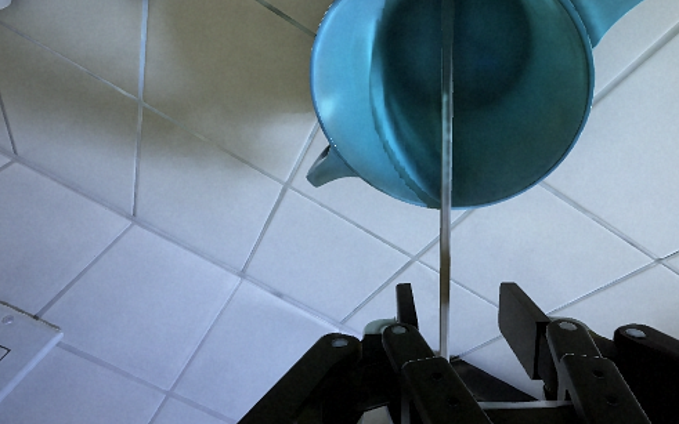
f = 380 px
**Measure the straight-line distance from the thin stick near (444, 223) to point (47, 95). Use inches. Roughly is fine.**
approx. 12 inches

**What's the 3D distance point (42, 419) to point (14, 198)? Use inches. Roughly is fine.**
approx. 7 inches

**In this picture, how far from the camera is point (358, 203)? Use inches. Roughly is fine.**
approx. 11 inches

**How far away does point (47, 95) sit from the point where this was shot? Use inches. Roughly is fine.**
approx. 12 inches

